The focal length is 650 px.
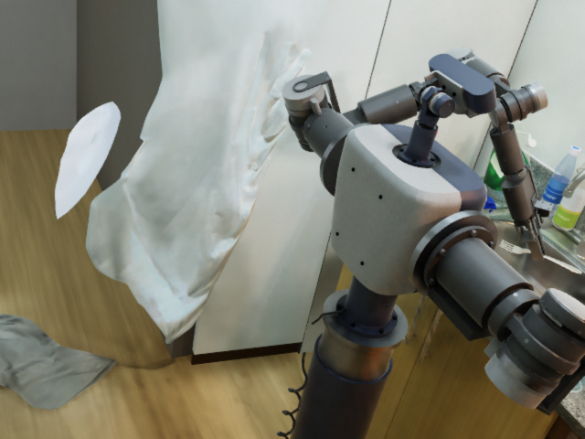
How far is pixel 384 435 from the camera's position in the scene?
77.02 inches

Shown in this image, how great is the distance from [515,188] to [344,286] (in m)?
0.900

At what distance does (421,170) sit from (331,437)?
2.252 feet

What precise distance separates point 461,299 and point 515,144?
0.386 m

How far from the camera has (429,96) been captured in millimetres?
1108

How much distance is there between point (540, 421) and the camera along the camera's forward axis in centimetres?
140.0

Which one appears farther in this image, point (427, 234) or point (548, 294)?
point (427, 234)

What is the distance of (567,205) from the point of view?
6.277 feet

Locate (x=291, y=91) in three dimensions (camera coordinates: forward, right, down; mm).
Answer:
(1458, -3, -290)

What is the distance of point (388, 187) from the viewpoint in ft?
3.644

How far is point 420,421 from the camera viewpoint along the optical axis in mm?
1785

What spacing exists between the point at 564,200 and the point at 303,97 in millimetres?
951

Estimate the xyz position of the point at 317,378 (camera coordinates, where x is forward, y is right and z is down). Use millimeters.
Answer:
(1425, 55, 350)

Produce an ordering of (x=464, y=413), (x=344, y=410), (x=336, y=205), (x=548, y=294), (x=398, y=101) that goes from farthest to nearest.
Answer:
(x=464, y=413) → (x=398, y=101) → (x=344, y=410) → (x=336, y=205) → (x=548, y=294)

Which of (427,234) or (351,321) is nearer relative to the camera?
(427,234)

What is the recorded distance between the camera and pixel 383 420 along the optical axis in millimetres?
1952

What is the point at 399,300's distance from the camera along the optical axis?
1.822 metres

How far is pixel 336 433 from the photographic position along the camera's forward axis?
1460 millimetres

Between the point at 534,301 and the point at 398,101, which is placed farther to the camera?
the point at 398,101

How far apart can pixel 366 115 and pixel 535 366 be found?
0.763 meters

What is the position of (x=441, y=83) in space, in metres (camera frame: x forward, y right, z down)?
(1.144, 0.263, -0.241)

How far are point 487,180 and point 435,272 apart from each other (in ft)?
3.666

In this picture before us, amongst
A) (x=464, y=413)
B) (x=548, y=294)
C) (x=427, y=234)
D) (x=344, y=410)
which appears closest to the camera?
(x=548, y=294)
